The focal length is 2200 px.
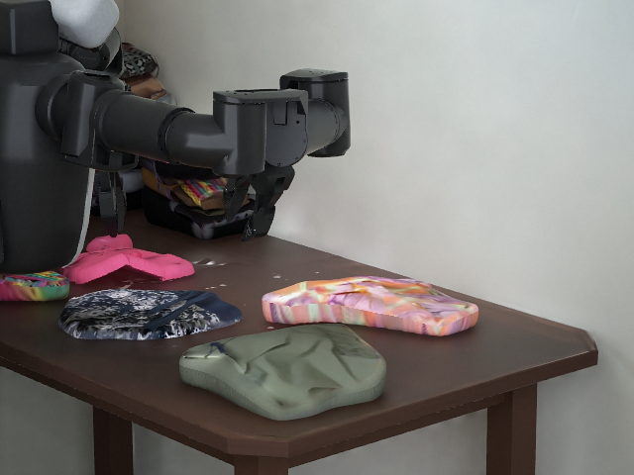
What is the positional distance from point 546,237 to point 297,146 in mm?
801

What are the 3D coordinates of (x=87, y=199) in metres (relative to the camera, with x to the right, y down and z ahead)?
(-0.364, -0.060, 3.493)

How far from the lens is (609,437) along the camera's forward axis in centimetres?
381.2

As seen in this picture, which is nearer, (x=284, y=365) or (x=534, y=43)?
(x=284, y=365)

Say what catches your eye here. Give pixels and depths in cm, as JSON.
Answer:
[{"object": "bright pink garment", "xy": [91, 266], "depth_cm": 406.7}, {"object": "orange patterned garment", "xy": [390, 309], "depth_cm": 378.7}, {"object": "grey-green garment", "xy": [293, 390], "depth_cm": 339.3}]

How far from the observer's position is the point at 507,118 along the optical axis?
12.718 feet

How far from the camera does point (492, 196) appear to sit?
12.925 feet

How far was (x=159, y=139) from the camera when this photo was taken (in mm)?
3164

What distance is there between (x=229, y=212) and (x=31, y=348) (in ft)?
1.381

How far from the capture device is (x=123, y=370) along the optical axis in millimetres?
3591

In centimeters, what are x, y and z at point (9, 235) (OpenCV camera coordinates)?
(-48.2, -0.4, 345.4)

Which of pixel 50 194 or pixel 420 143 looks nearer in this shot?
pixel 50 194

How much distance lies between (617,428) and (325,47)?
96.4 cm

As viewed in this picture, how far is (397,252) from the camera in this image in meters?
4.169

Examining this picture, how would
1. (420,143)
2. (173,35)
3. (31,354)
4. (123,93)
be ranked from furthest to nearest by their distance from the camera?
1. (173,35)
2. (420,143)
3. (31,354)
4. (123,93)

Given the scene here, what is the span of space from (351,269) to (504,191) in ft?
1.322

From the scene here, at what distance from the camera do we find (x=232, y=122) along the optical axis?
3110 millimetres

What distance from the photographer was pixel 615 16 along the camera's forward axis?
3.637m
